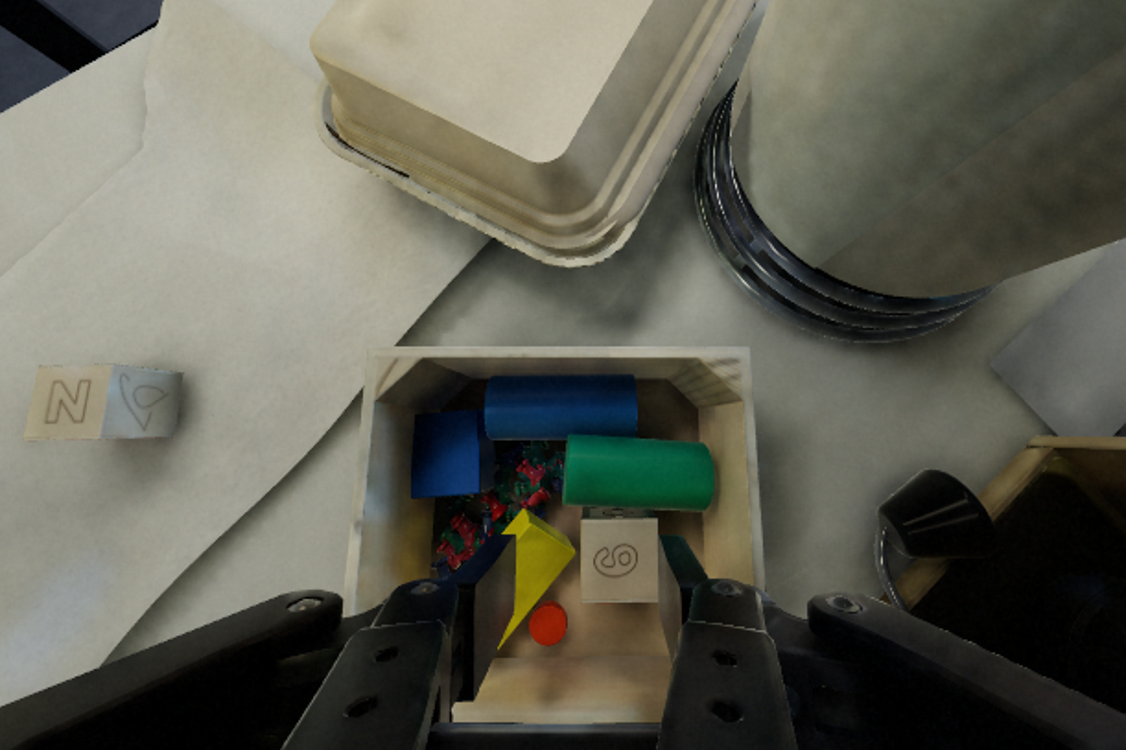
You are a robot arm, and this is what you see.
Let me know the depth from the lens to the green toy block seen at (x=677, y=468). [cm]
16 centimeters
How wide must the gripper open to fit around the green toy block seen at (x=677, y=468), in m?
0.03 meters
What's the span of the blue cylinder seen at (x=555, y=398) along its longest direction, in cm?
6 centimeters
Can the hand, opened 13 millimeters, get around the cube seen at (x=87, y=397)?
no
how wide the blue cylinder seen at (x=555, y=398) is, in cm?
3 centimeters
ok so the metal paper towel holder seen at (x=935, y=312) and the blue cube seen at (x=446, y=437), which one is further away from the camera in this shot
the metal paper towel holder
